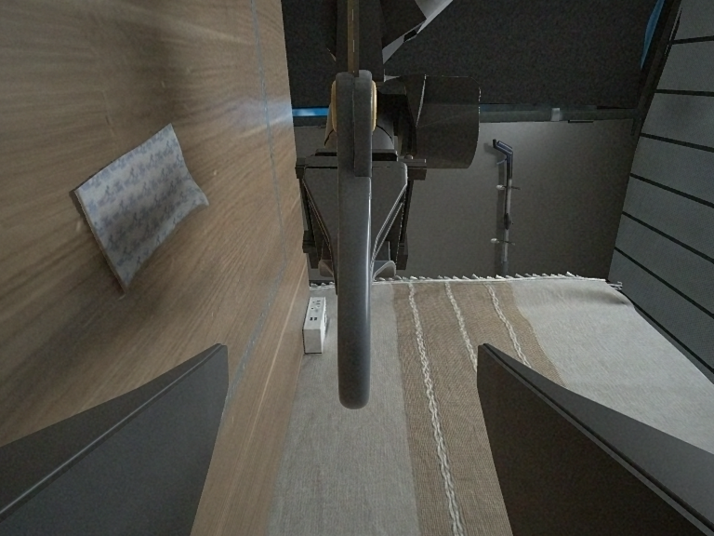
Measured along the approach axis, the fingertips are short of the scissors by 2 cm.
To face the white rectangular packet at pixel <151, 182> head-on, the hand should translate 14 cm to the left and 7 cm up.
From the viewpoint of this photo, the white rectangular packet is 26 cm away.
The distance from the fingertips to point <119, 86> is 25 cm.
Pointing the TCP at the scissors means moving it in the image down.
Only counting the approach direction, point <229, 261> is forward of the fingertip plane by 32 cm.
